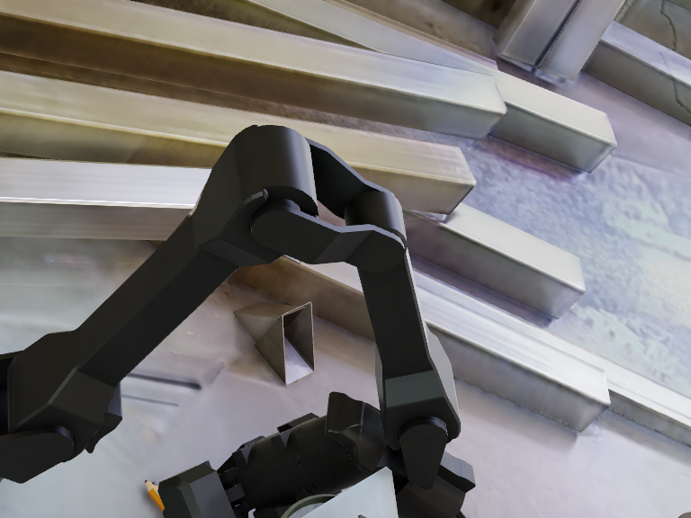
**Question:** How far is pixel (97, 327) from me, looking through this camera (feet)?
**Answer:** 6.0 ft

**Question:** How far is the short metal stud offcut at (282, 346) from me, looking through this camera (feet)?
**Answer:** 7.4 ft

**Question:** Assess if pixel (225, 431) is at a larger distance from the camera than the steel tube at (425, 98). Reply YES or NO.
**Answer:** NO

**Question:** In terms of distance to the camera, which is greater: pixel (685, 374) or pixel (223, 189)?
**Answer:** pixel (685, 374)

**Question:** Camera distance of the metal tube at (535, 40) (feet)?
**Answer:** 9.4 ft

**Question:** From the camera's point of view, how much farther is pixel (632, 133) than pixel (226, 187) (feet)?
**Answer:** 3.9 ft

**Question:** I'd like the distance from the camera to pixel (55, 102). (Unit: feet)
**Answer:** 7.1 ft

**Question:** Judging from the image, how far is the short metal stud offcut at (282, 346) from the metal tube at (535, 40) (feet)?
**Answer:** 2.4 ft

